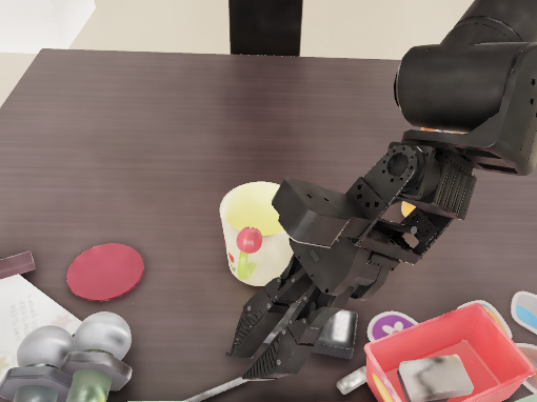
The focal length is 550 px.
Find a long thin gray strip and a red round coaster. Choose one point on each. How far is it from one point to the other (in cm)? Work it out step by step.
Long thin gray strip: pixel (231, 383), depth ≈ 56.4 cm
Red round coaster: pixel (116, 263), depth ≈ 68.0 cm
Difference in the image plane ≈ 18.9 cm
Depth difference = 68.0 - 56.4 = 11.6 cm
Total distance = √(difference in the image plane² + depth difference²) = √(18.9² + 11.6²) = 22.2 cm
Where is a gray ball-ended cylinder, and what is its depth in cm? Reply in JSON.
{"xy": [92, 380], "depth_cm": 51.9}
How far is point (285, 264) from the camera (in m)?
0.656
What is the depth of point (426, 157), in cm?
44.0
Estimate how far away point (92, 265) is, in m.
0.676
